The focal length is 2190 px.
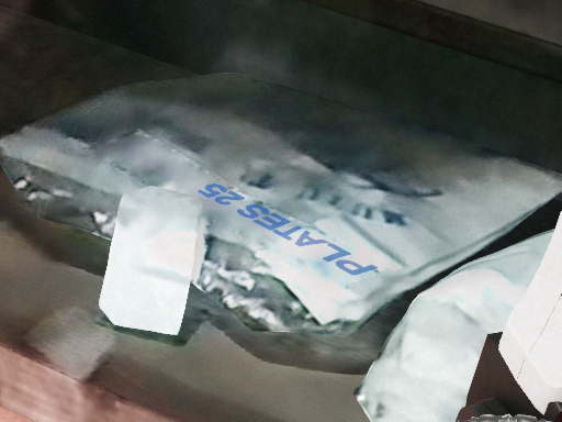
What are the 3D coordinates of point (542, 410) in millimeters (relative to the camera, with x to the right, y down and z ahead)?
(116, 88, 970)

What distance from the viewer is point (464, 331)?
137.6 centimetres

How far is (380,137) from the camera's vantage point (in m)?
1.719

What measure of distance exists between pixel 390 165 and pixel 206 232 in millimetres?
180

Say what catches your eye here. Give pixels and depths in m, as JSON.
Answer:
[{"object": "plastic bag package", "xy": [287, 180], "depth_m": 1.597}]

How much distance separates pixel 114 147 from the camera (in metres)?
1.625

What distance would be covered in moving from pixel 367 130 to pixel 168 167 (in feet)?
0.672

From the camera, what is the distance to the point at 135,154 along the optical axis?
1.615 m

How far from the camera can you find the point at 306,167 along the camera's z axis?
5.319 feet

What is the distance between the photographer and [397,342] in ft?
4.617

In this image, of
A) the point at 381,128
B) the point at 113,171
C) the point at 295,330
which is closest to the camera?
the point at 295,330

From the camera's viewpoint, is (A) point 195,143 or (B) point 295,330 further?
(A) point 195,143

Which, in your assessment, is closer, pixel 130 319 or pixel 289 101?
pixel 130 319

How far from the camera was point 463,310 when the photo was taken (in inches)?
54.66

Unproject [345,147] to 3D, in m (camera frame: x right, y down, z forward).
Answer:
(0.049, -0.048, 1.680)

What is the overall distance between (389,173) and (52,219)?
0.841ft

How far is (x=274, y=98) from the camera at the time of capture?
5.814 ft

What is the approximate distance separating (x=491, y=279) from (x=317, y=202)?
0.210 metres
